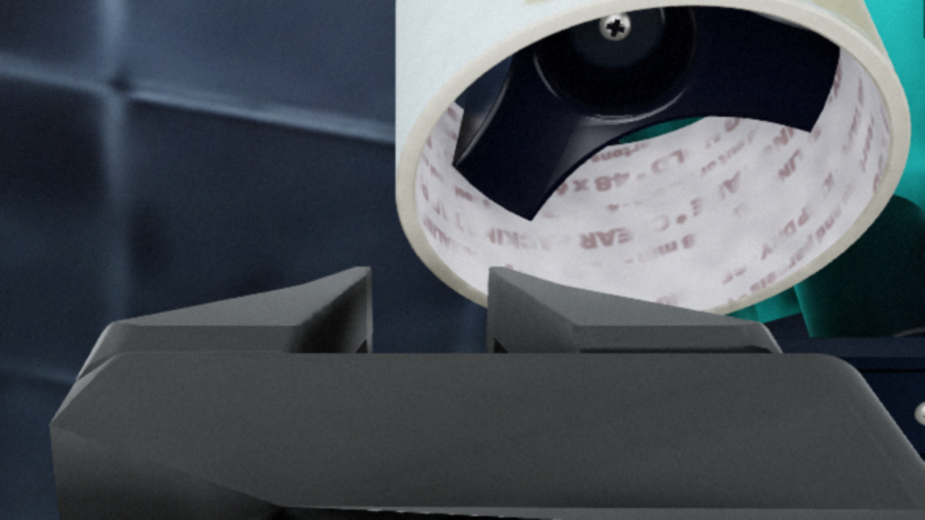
State the gripper-frame displacement from the fingertips to pixel (482, 328). Round it.
right 0.02 metres; down 0.07 metres; forward 0.11 metres
How much do the fingers need to go left or right to get in line with pixel (907, 37)? Round it.
right 0.11 metres
What vertical jog, in the gripper's own frame, puts the fingertips in line with pixel (17, 464)? Round it.
down 0.13 metres
Pixel (17, 464), left of the hand or right of it?
left
